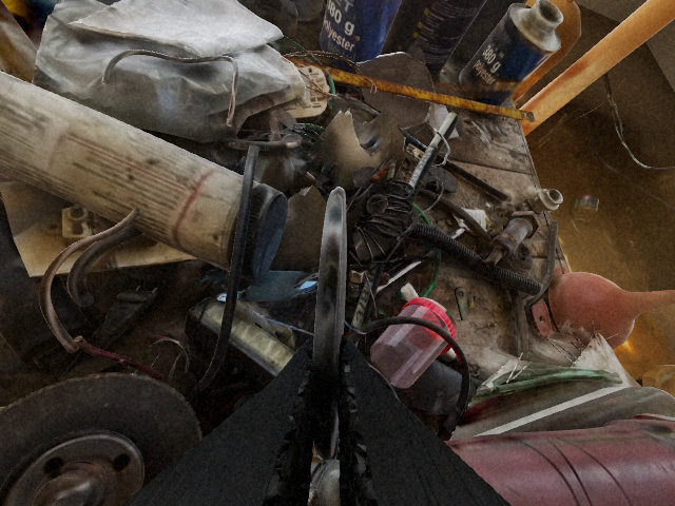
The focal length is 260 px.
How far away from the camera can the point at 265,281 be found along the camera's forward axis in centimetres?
19.9

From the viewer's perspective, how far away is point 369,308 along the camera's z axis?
0.767ft

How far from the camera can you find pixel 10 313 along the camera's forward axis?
153mm

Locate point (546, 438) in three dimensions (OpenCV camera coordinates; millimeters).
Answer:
(120, 106, 151)

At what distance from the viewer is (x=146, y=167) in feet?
0.435

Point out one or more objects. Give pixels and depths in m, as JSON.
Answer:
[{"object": "small fitting", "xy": [542, 197], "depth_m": 0.352}, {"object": "jar", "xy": [400, 358], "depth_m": 0.190}, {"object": "long beige cylinder", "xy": [98, 177], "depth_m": 0.134}]

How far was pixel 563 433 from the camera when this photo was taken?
0.157 m

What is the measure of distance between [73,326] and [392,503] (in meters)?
0.230

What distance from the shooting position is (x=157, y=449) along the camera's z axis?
0.119 metres

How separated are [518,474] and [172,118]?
29.6 cm

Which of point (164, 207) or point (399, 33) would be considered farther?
point (399, 33)

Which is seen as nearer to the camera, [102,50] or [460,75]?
[102,50]

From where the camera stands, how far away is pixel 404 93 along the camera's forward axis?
349 millimetres

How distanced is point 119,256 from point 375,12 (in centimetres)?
35.0

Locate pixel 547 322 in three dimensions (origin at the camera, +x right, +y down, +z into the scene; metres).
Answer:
(0.253, 0.083, 0.318)

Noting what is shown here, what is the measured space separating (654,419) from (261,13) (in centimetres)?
51.7

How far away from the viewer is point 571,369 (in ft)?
0.802

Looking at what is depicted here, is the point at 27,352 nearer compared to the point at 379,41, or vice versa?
the point at 27,352
